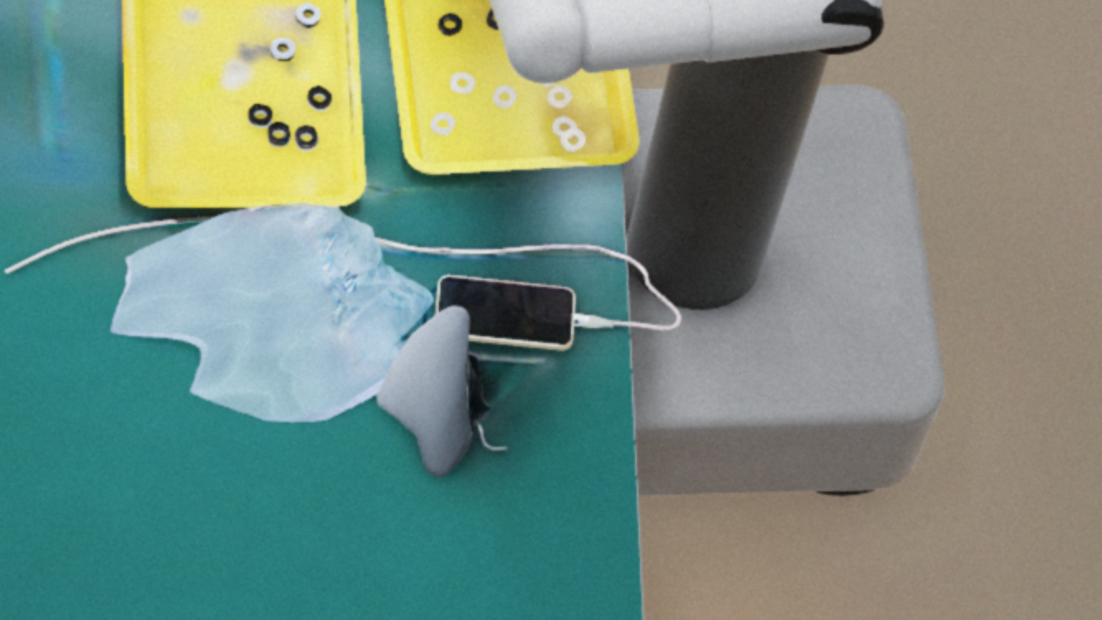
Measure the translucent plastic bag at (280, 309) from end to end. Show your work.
True size ≈ 28.3 cm
Edges: (164, 239), (385, 373)
Apparent size = √((385 - 164)² + (373 - 239)²) = 258 px
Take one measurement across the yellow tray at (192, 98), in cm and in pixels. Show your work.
True size ≈ 26.0 cm
Edges: (124, 79), (359, 75)
Apparent size = √((359 - 124)² + (79 - 75)²) = 235 px
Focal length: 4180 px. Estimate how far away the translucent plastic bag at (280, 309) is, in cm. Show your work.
Distance = focal length × true size / apparent size = 4180 × 28.3 / 258 = 458.5 cm
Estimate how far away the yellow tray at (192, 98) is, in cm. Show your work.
Distance = focal length × true size / apparent size = 4180 × 26.0 / 235 = 462.5 cm
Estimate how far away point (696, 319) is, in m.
5.080
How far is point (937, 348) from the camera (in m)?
5.082
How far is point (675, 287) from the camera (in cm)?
505.2
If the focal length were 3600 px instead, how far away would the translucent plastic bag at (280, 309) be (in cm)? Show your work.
Distance = focal length × true size / apparent size = 3600 × 28.3 / 258 = 394.9 cm
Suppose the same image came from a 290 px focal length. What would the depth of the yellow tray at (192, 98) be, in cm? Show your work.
Distance = focal length × true size / apparent size = 290 × 26.0 / 235 = 32.1 cm
